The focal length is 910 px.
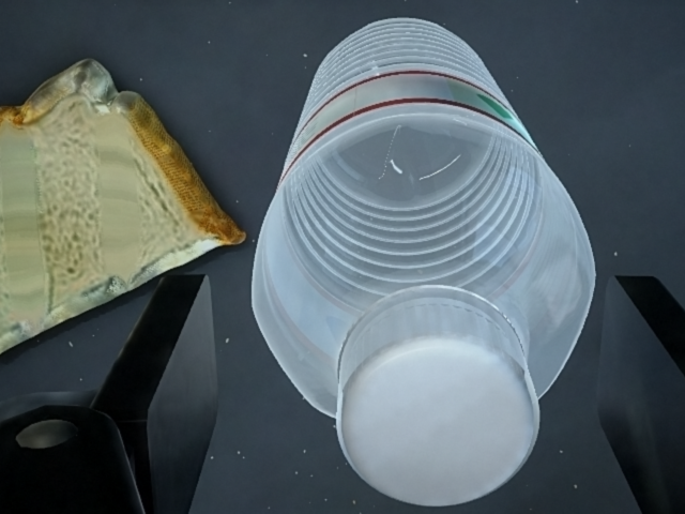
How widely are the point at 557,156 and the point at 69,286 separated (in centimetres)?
17.3

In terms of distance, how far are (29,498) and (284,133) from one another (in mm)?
243

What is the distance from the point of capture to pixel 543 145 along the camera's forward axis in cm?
30.3

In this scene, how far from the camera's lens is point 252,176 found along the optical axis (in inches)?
12.22

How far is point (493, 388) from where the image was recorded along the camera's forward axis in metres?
0.115

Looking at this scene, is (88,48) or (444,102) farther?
(88,48)

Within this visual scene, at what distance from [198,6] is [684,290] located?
0.193 metres

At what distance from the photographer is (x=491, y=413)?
0.383 ft

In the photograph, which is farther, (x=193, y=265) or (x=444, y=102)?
(x=193, y=265)

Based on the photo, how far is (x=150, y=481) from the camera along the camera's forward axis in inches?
3.48

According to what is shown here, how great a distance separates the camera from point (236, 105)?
302mm

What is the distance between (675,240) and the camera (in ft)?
1.029

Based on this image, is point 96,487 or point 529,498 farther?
point 529,498

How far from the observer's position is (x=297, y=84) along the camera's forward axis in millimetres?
298

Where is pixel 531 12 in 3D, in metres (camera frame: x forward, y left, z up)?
(0.287, -0.060, 0.078)

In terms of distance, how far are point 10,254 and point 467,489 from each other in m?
0.235

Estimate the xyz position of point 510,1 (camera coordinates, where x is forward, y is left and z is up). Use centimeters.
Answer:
(28.6, -5.3, 8.1)

